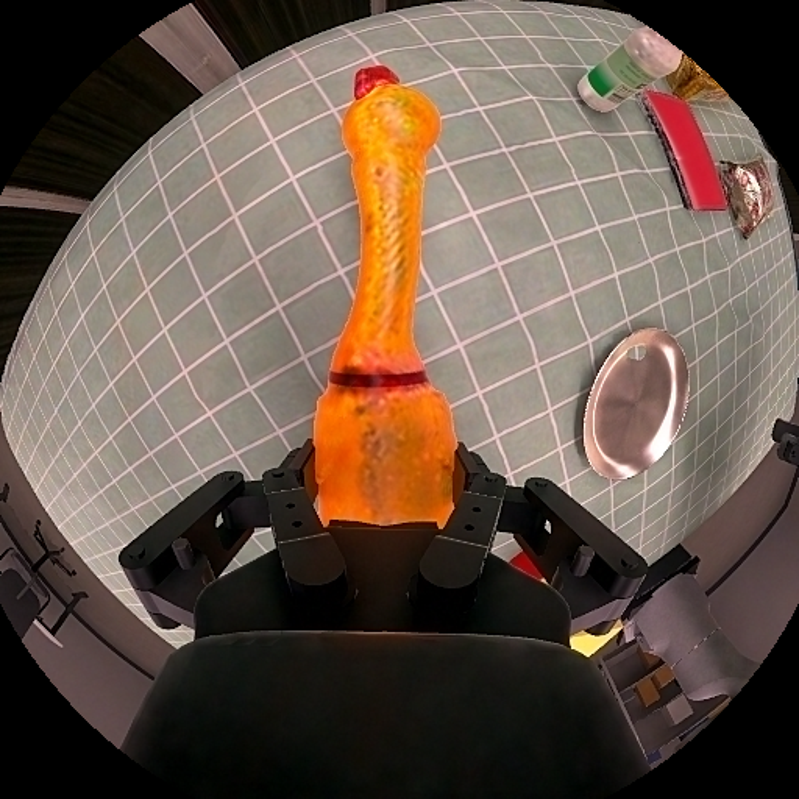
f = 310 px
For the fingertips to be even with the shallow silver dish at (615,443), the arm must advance 7.0 centimetres.
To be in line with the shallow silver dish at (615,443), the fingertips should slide 20.5 centimetres to the right.
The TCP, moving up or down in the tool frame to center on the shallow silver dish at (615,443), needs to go 2.9 centimetres down.
